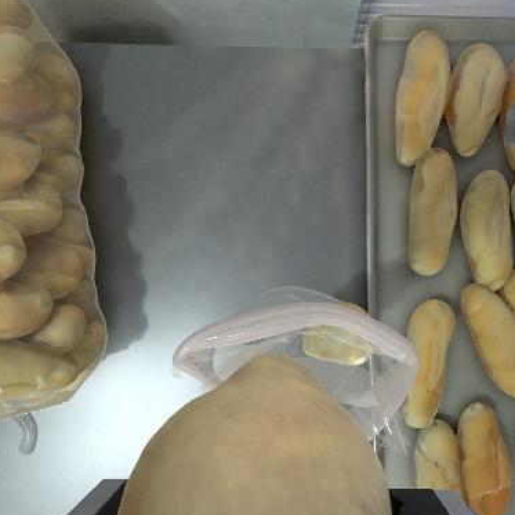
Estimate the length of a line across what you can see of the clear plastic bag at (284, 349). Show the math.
Actual size ≈ 14.6 cm
Endpoints: (208, 325), (409, 390)
Size in pixels = √((409 - 208)² + (390 - 325)²) = 211 px
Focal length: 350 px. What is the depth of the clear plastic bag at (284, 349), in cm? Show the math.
Depth = focal length × actual size / size in pixels = 350 × 14.6 / 211 = 24.2 cm
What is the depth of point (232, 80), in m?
0.451
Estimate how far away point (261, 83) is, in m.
0.453
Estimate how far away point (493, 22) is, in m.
0.444
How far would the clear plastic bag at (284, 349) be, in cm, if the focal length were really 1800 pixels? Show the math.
Depth = focal length × actual size / size in pixels = 1800 × 14.6 / 211 = 124.5 cm
